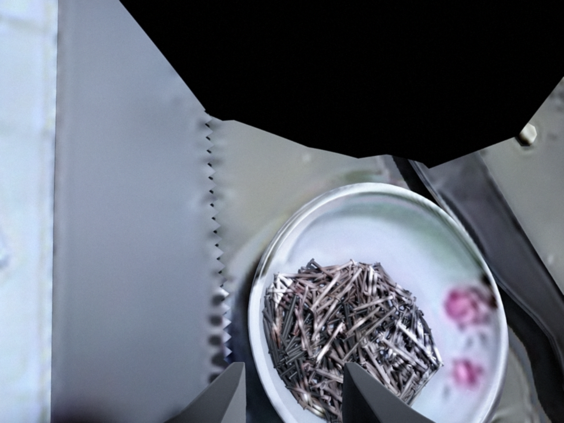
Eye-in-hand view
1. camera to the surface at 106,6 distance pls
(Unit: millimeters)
195 millimeters
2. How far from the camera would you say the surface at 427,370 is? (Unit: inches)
8.5 inches
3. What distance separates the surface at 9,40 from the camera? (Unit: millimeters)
182 millimeters
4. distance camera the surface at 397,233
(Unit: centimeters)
22.0 centimeters
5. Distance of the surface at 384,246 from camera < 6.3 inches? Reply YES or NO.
NO
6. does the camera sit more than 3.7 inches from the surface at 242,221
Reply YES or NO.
YES
